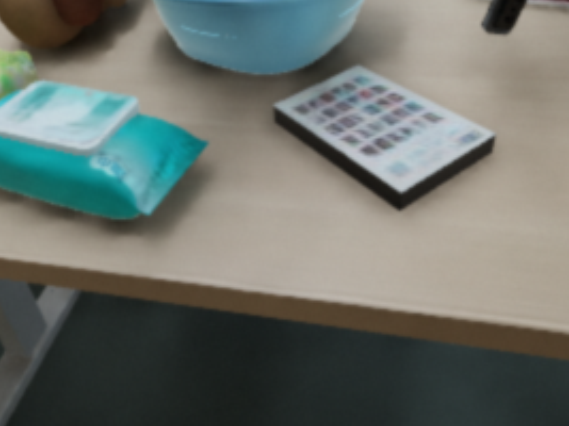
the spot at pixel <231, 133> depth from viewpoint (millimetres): 512
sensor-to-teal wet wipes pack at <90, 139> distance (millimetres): 414
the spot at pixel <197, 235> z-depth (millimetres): 423
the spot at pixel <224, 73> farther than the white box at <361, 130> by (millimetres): 112
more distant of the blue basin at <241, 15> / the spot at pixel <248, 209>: blue basin at <241, 15>
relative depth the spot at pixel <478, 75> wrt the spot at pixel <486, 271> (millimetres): 169
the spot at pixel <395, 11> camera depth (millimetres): 662
